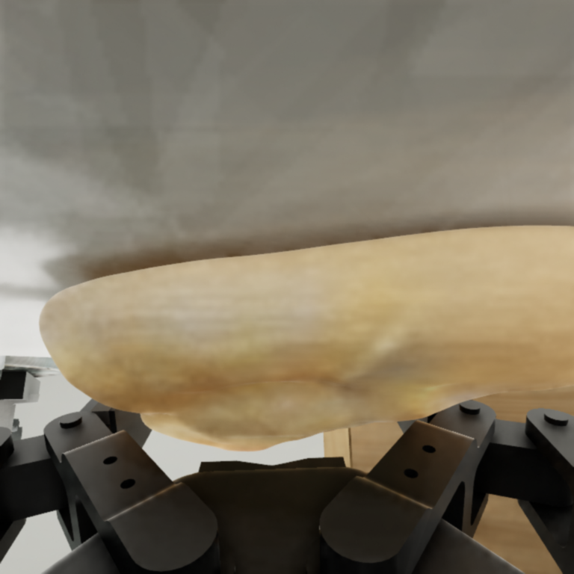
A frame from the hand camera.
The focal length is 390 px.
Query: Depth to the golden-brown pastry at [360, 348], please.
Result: roughly 60 millimeters
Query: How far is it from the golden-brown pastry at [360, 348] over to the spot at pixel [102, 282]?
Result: roughly 48 millimeters
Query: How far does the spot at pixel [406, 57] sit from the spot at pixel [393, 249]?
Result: roughly 31 millimeters
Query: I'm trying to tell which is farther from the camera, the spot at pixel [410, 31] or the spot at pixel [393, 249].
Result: the spot at pixel [393, 249]
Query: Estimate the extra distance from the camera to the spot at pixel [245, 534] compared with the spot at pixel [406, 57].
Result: roughly 32 millimeters
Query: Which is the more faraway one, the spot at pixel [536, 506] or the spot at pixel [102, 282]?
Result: the spot at pixel [536, 506]
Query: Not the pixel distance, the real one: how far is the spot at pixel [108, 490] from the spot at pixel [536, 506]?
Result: roughly 96 millimeters
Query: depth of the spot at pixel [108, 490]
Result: roughly 68 millimeters
